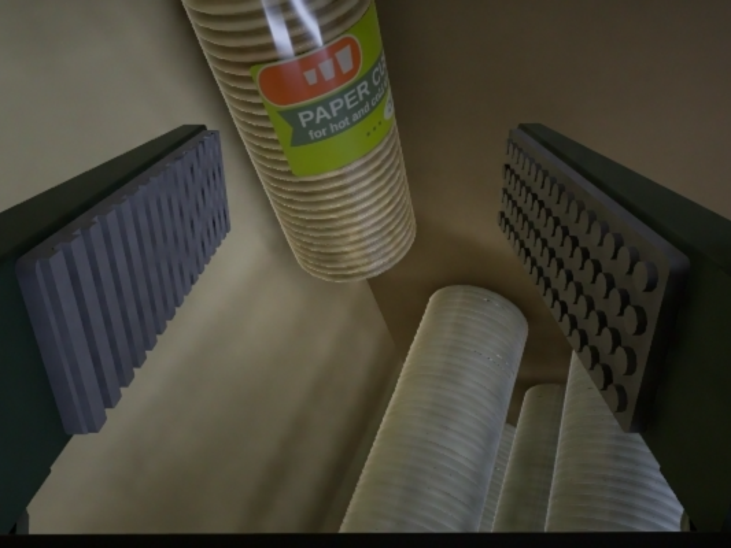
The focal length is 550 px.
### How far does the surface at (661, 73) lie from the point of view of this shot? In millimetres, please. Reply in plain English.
Close to 156mm.

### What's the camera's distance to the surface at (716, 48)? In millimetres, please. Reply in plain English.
About 146mm from the camera.

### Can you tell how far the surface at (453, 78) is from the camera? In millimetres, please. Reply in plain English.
The surface at (453, 78) sits about 185mm away.

